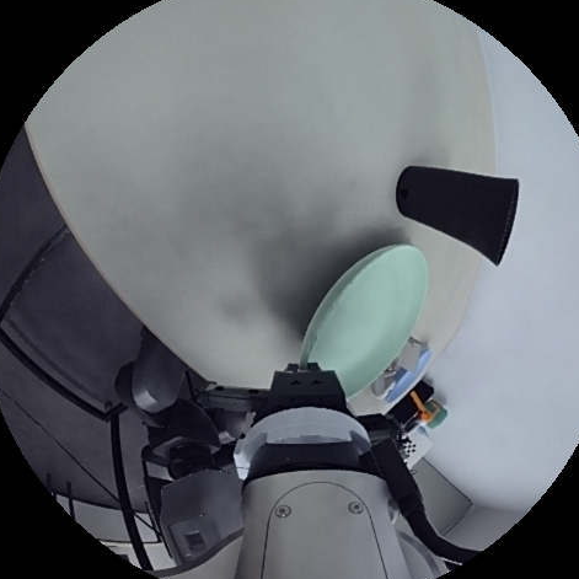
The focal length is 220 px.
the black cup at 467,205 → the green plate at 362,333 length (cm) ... 17
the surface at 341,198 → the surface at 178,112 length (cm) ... 14
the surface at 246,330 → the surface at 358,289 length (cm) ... 11
